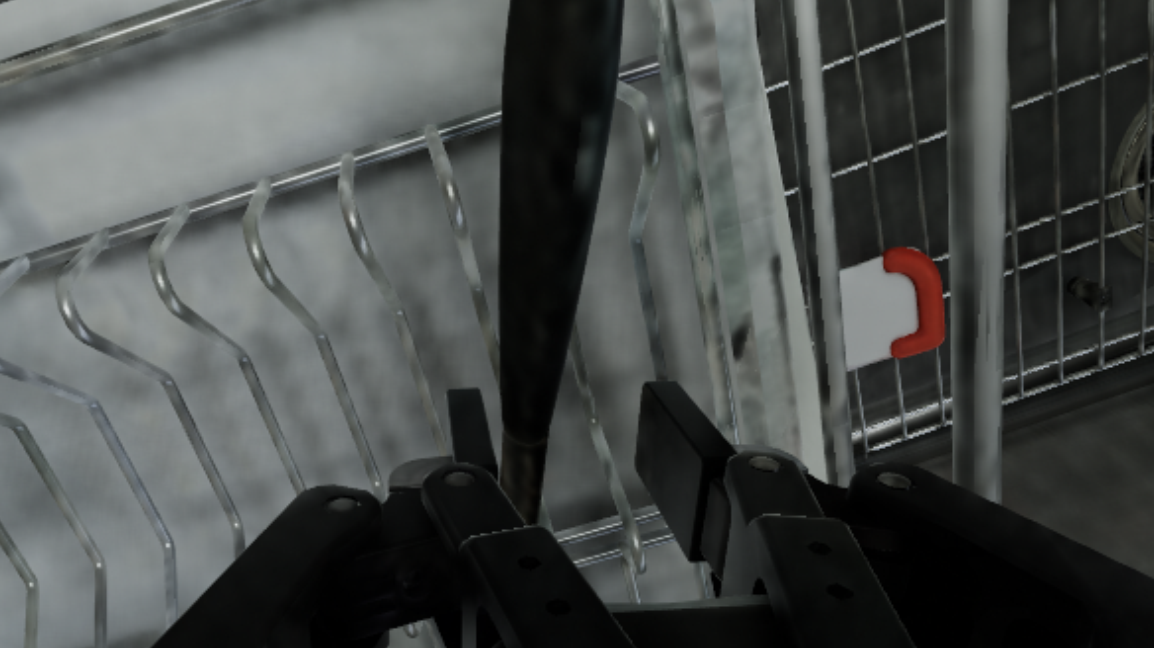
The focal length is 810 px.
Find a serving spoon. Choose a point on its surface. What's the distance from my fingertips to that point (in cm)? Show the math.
Where the fingertips would meet: pixel (559, 425), depth: about 17.6 cm
Serving spoon: pixel (542, 269), depth: about 17.7 cm
Ahead = object depth - fingertip depth = 17.7 - 17.6 = 0.1 cm
Right of the fingertips: about -0.3 cm
Down from the fingertips: about -3.4 cm
Total distance = sqrt(ahead^2 + right^2 + down^2) = sqrt(0.1^2 + (-0.3)^2 + (-3.4)^2) = 3.4 cm
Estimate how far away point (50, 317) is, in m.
0.253
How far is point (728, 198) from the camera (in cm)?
25.2
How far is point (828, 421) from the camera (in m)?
0.191
